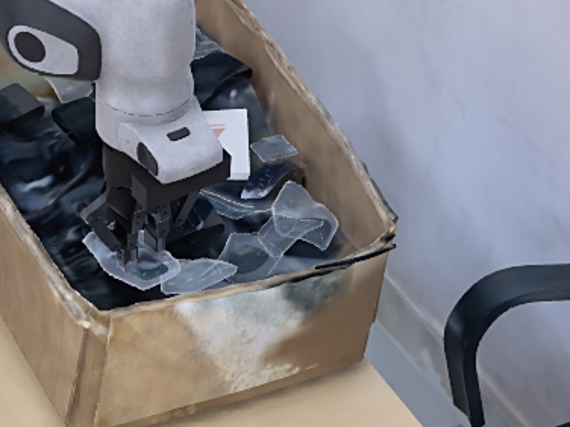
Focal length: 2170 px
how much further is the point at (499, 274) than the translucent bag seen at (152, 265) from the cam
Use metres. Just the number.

0.32

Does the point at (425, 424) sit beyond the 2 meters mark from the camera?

yep

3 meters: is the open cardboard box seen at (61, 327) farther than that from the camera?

nope

